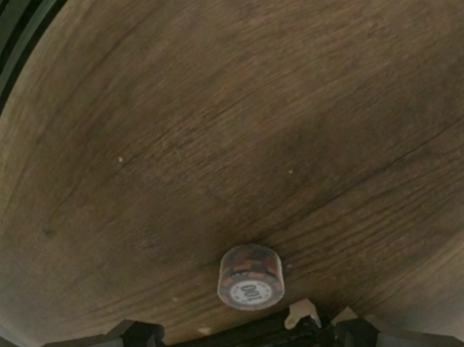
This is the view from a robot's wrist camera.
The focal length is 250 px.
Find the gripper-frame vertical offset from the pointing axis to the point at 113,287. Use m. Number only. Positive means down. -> +0.021
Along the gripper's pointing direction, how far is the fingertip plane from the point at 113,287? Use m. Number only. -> 0.111
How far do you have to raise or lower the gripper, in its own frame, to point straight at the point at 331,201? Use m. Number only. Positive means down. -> -0.054
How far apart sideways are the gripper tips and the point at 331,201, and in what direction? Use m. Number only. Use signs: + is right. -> +0.049
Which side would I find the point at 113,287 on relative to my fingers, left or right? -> left
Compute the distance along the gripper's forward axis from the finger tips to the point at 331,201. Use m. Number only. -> 0.057
